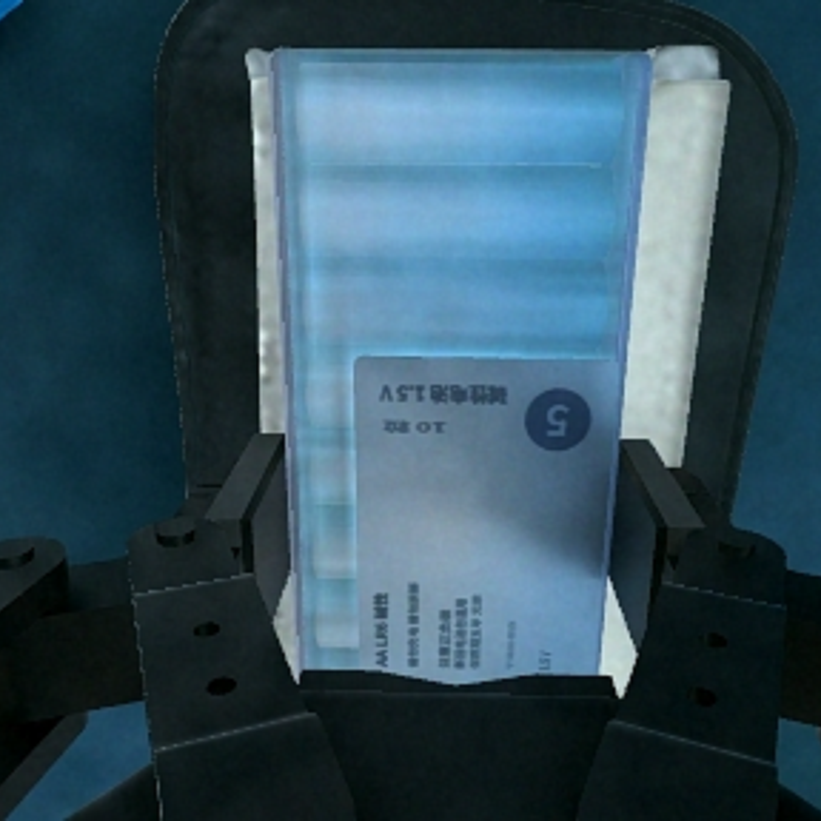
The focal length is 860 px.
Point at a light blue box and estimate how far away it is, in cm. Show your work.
Location: (460, 252)
Endpoints: (282, 366), (626, 366)
Size in the image = 626 - 282 = 344 px
Physical size ≈ 5.3 cm
Depth = focal length · physical size / size in the image = 860 · 5.3 / 344 = 13.2 cm
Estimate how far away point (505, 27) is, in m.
0.157
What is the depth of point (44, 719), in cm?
10.5
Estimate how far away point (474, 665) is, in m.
0.151
